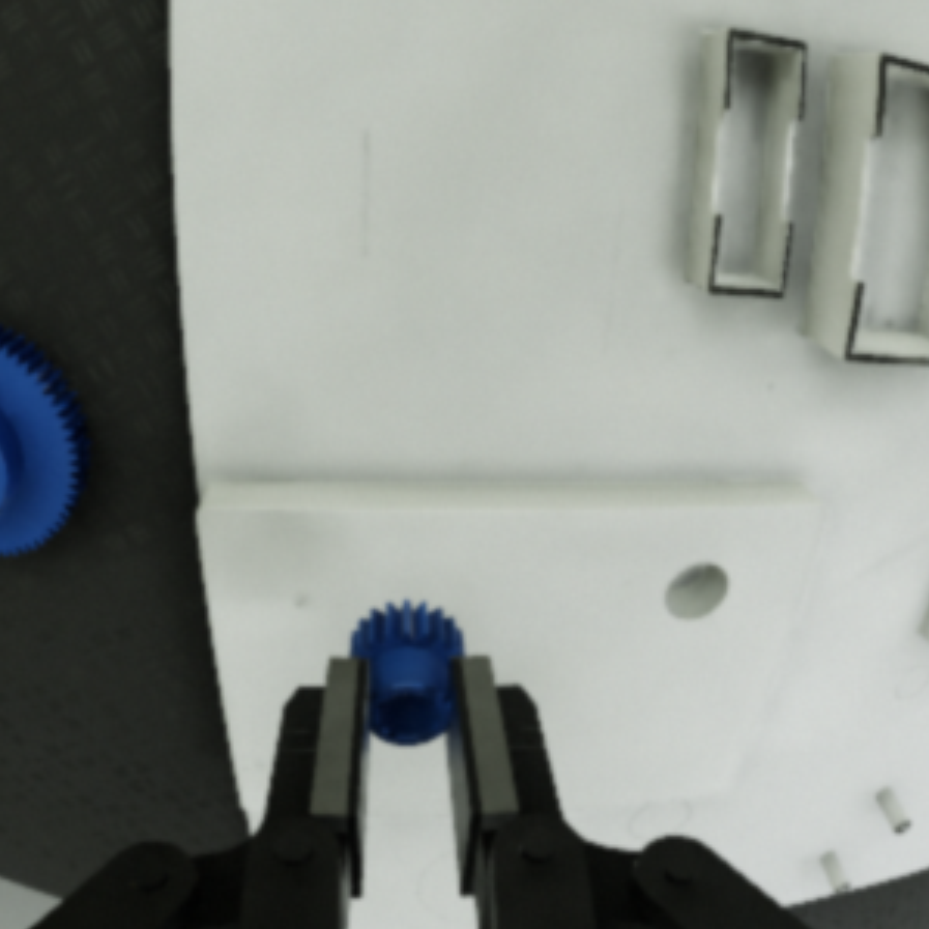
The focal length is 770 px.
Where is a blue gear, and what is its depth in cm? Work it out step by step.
Position in the image: (405, 697)
Endpoints: (407, 599), (407, 745)
Apparent size = 745 - 599 = 146 px
Actual size ≈ 2.7 cm
Depth = focal length · actual size / apparent size = 770 · 2.7 / 146 = 14.2 cm
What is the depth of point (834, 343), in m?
0.147
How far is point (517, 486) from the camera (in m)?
0.175
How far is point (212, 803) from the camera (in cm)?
23.3
